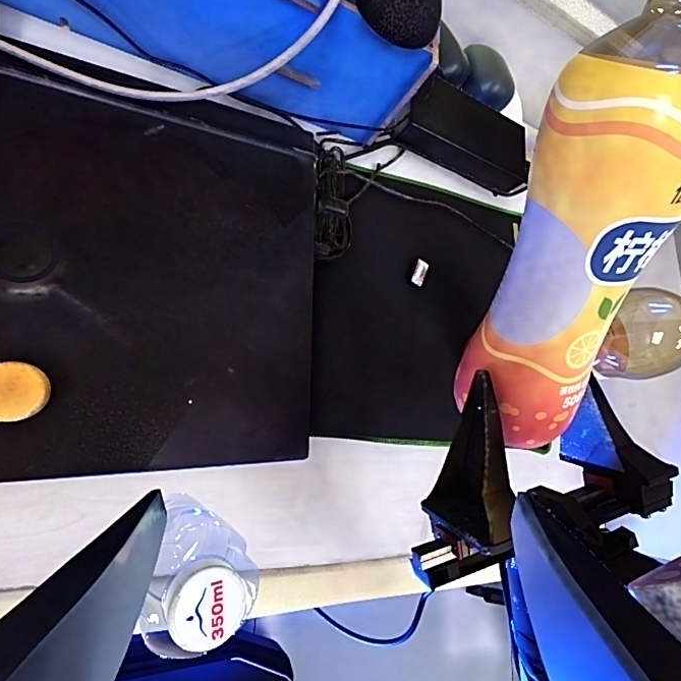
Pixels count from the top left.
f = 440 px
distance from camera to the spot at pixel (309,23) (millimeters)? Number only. 301
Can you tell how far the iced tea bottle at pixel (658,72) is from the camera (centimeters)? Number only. 13.0
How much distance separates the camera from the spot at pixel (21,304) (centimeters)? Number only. 26.1
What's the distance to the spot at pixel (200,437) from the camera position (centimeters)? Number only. 29.2
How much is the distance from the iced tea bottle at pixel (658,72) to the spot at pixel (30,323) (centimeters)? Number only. 31.3
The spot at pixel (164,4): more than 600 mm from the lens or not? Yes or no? No.
